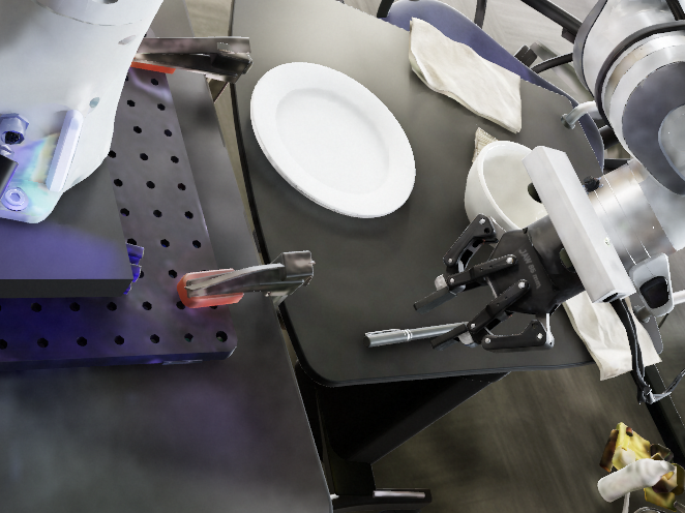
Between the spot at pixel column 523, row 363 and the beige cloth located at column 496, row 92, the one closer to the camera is the spot at pixel column 523, row 363.
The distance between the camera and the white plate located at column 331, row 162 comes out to 98 centimeters.
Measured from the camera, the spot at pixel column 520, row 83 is 126 centimeters away.
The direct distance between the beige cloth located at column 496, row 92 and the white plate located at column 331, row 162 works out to 32 centimeters.
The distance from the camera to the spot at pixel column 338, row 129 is 101 centimeters.
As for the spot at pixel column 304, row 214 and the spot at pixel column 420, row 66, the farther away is the spot at pixel column 420, row 66.
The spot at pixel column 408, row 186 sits 100 centimeters from the camera.
